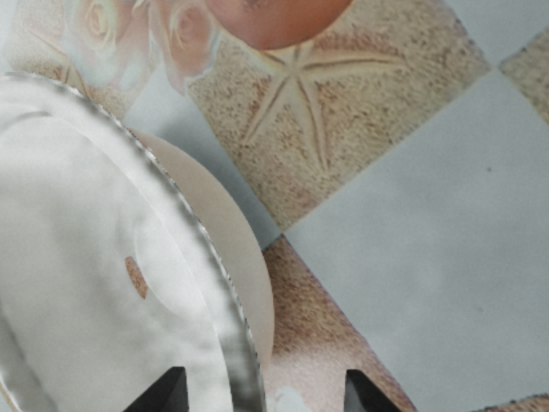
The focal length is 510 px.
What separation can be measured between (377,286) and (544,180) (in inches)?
1.82

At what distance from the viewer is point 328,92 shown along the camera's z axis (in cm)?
12.5

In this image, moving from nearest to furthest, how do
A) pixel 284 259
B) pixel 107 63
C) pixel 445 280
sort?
pixel 445 280
pixel 284 259
pixel 107 63

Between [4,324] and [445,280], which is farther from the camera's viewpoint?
[4,324]

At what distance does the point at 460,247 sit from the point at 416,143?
2.5 centimetres

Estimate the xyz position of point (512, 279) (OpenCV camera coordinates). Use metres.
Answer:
(0.051, 0.016, 0.114)

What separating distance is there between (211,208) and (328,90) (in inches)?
1.59

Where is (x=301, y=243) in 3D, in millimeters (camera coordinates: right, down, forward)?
(7, 10, 141)

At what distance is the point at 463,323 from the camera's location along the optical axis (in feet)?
0.406

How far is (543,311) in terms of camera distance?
0.113 m

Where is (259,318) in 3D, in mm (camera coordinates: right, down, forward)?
(-4, 28, 126)

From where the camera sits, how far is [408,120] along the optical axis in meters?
0.117

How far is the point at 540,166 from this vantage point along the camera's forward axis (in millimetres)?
105

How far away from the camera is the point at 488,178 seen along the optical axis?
11.1 centimetres

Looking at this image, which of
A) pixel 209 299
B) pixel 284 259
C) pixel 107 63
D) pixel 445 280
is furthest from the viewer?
pixel 107 63

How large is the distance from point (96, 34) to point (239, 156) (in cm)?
6.9

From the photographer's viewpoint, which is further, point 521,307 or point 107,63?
point 107,63

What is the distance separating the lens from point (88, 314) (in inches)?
7.70

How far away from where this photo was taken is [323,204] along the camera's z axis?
0.438 ft

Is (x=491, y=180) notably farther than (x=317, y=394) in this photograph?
No

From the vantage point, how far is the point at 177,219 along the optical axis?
9.7 centimetres

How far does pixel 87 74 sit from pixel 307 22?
9.0cm

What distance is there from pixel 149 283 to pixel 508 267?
12.1 centimetres
